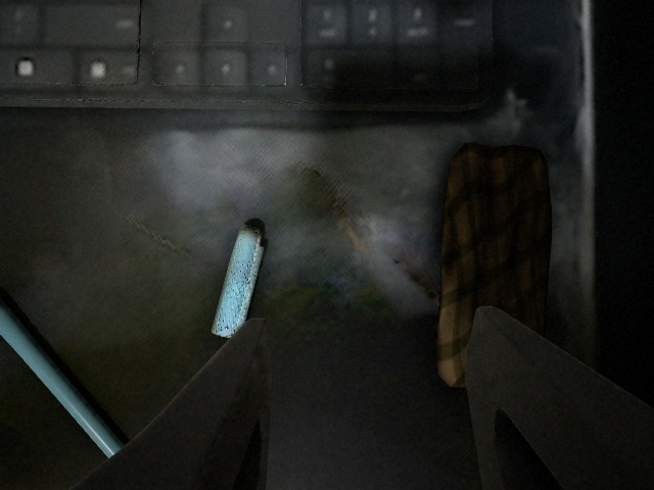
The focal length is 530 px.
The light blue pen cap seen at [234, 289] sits twenty-three centimetres from the camera.
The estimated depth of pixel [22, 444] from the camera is twenty-four centimetres.
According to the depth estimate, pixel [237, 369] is six centimetres from the camera.
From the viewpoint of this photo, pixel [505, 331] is seven centimetres away.
